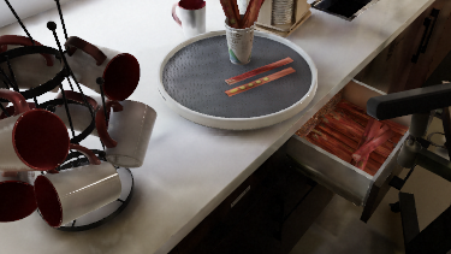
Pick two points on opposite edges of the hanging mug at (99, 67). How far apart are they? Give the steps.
Actual size: about 7.8 cm
Edge pixels: (92, 90), (106, 47)
Size in the image = sqrt((106 - 92)^2 + (90 - 47)^2) = 45 px
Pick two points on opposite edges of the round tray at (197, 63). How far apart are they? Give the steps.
Actual size: about 44.6 cm
Edge pixels: (156, 79), (317, 79)
Size in the image = 317 - 156 = 161 px
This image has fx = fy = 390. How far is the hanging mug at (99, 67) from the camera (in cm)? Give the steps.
Distance from the camera = focal length * actual size / size in the image = 390 * 7.8 / 45 = 67.6 cm
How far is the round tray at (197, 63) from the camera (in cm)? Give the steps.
Distance from the camera = focal length * actual size / size in the image = 390 * 44.6 / 161 = 108.0 cm
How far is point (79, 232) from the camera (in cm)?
75.7
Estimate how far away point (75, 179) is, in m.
0.620
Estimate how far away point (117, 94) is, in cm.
71.2
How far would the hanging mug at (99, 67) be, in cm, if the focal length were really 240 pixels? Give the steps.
Distance from the camera = focal length * actual size / size in the image = 240 * 7.8 / 45 = 41.6 cm
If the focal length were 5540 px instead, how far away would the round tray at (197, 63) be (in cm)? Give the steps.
Distance from the camera = focal length * actual size / size in the image = 5540 * 44.6 / 161 = 1534.7 cm
